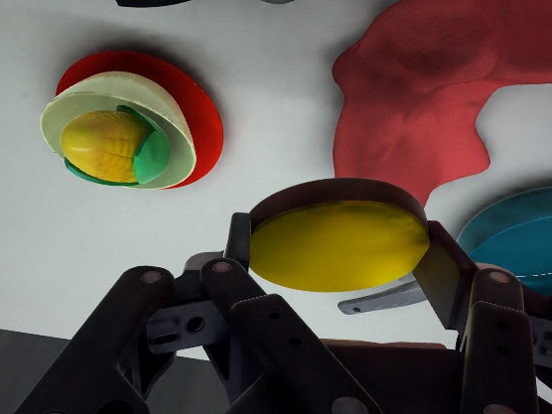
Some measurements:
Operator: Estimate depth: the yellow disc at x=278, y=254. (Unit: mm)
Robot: 165 mm.
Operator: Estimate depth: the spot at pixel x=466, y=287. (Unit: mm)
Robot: 135 mm.
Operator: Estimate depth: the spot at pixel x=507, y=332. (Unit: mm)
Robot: 98 mm.
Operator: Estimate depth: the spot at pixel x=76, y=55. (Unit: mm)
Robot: 246 mm.
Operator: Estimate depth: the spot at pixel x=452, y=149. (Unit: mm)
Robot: 262 mm.
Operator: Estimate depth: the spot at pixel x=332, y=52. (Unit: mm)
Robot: 237 mm.
